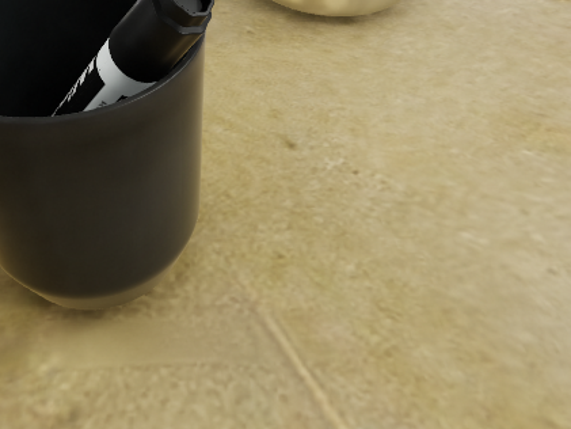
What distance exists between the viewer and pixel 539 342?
22.6 cm

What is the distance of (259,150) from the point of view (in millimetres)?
269

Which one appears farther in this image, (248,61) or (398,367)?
(248,61)

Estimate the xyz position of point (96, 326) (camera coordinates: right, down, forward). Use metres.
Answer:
(-0.070, 0.041, 0.203)

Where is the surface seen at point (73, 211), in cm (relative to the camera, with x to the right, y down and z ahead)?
(-5.8, -0.1, 14.7)

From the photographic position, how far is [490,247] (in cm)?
25.1

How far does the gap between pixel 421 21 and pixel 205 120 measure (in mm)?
159

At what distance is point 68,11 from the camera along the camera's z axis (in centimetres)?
18.2

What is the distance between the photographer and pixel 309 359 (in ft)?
0.683

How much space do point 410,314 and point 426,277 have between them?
0.063ft

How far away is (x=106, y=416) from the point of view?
18.4 cm

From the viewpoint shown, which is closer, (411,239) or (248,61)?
(411,239)

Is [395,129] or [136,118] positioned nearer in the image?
[136,118]

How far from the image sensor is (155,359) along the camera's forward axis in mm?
199

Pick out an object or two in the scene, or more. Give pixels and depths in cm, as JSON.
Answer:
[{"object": "black cup", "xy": [132, 197], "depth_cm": 15.3}]

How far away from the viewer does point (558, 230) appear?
0.858 ft

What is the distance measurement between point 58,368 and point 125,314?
0.099 feet

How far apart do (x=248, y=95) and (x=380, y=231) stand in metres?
0.101
